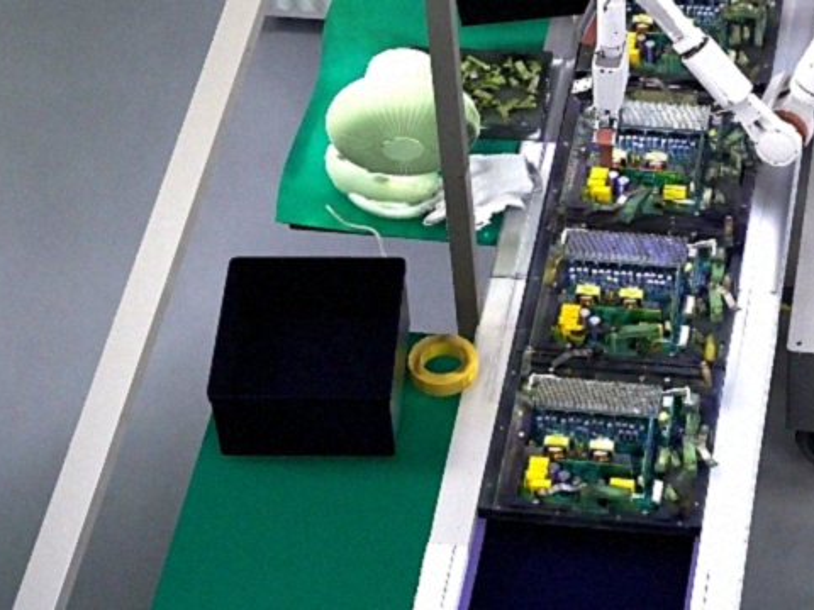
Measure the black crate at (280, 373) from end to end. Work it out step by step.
True size ≈ 28.1 cm
Edges: (211, 355), (407, 355)
Apparent size = 407 - 211 = 196 px
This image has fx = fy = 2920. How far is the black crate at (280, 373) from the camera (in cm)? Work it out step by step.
Depth = focal length · true size / apparent size = 2920 · 28.1 / 196 = 418.6 cm
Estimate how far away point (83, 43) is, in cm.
596.4
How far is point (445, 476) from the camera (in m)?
4.077
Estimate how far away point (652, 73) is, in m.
4.645
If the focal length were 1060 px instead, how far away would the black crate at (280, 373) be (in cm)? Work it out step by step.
Depth = focal length · true size / apparent size = 1060 · 28.1 / 196 = 152.0 cm
